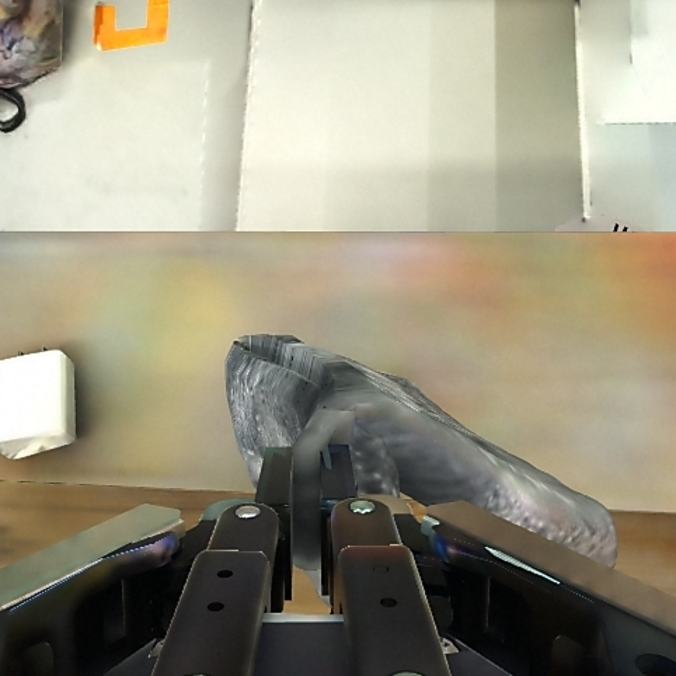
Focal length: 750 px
Of pixel (234, 514) and the white charger at (45, 407), the shallower in depth is pixel (234, 514).
Pixel (58, 650) lies at roughly 122 mm from the camera.
Comparing pixel (379, 431) with pixel (505, 637), the nearer to the camera is pixel (505, 637).
The 3D distance between pixel (164, 365) and the white charger at (45, 407) comes to 66 mm.
Pixel (234, 514) lies at a distance from pixel (460, 358) of about 273 mm.
